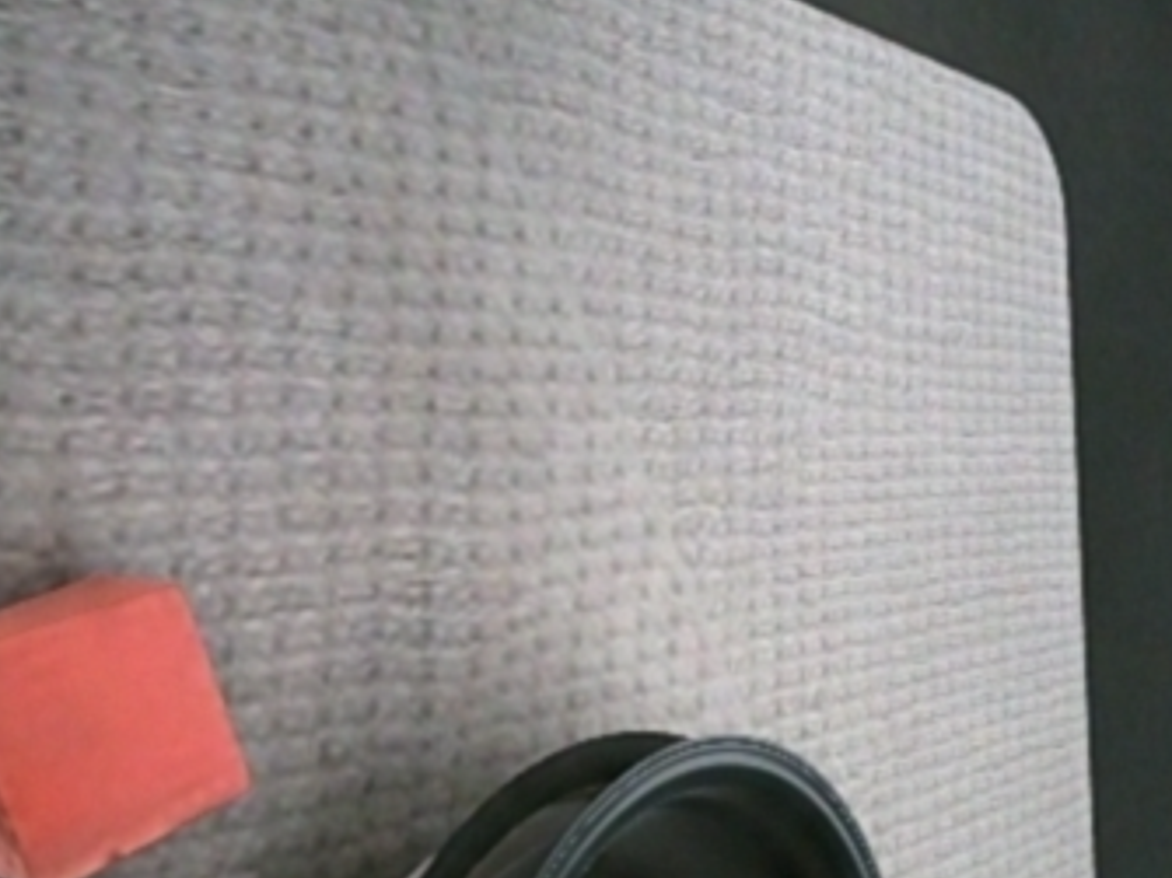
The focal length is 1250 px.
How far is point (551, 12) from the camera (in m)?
0.29
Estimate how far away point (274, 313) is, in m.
0.24
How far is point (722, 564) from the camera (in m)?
0.33
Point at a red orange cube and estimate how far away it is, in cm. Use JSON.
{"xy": [85, 715], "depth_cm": 17.5}
